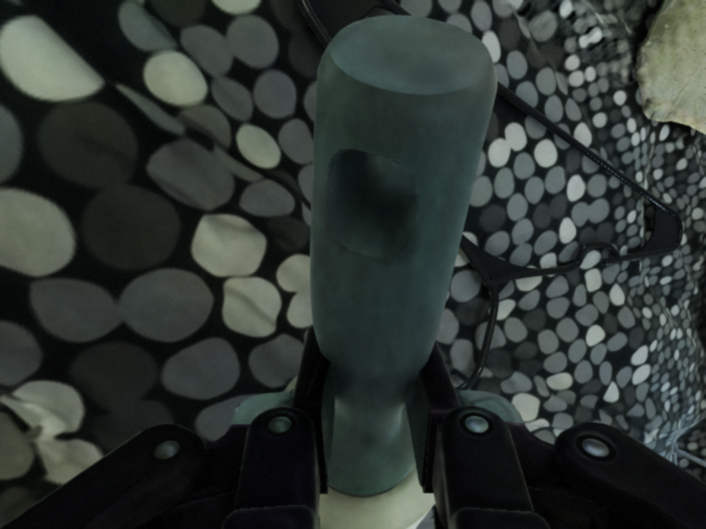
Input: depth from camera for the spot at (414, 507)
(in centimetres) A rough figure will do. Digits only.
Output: 15
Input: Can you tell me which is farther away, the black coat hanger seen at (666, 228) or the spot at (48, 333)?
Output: black coat hanger seen at (666, 228)
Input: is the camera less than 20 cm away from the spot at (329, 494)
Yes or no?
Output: yes
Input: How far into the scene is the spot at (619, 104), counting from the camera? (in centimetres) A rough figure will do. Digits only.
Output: 41
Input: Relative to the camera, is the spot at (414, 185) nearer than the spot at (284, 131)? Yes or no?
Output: yes
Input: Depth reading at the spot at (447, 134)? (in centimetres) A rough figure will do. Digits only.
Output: 5
